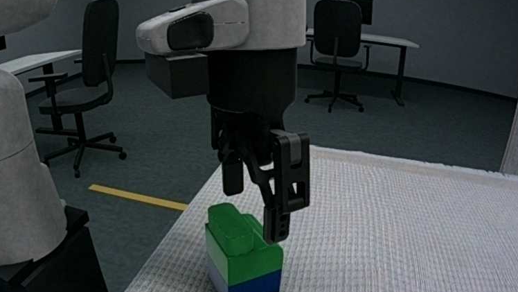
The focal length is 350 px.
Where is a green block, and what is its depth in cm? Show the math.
Pixel: (240, 264)
Endpoints: (217, 203), (260, 276)
Span in pixels = sqrt((260 - 217)^2 + (276 - 203)^2) = 85 px
Actual span ≈ 8.6 cm
Depth = focal length * actual span / span in pixels = 350 * 8.6 / 85 = 35.4 cm
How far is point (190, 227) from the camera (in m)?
0.478
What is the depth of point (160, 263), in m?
0.412
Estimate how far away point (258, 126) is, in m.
0.258
